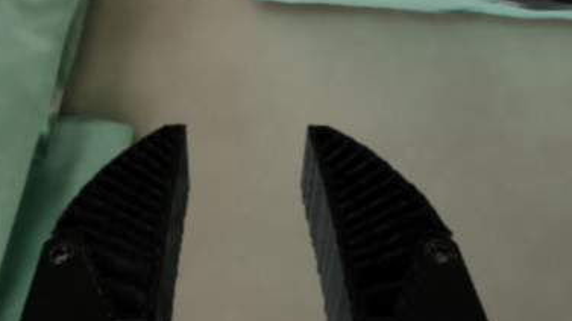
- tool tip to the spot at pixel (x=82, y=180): 168 mm
